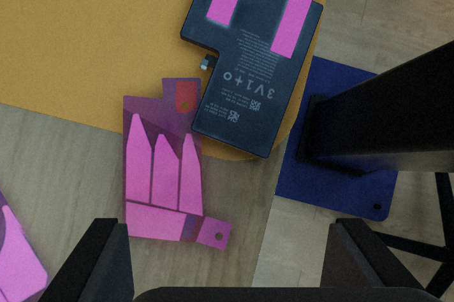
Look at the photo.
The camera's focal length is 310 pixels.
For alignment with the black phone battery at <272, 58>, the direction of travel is right.
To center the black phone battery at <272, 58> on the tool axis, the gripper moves 2.7 cm right and 5.3 cm up.
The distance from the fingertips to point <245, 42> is 11.2 cm.
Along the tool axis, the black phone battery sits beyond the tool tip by 9.2 cm.
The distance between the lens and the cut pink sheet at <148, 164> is 16.0 cm.
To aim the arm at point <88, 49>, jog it 6.9 cm left and 5.7 cm up.
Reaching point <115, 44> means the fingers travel 5.5 cm left, 5.9 cm up and 9.6 cm forward.
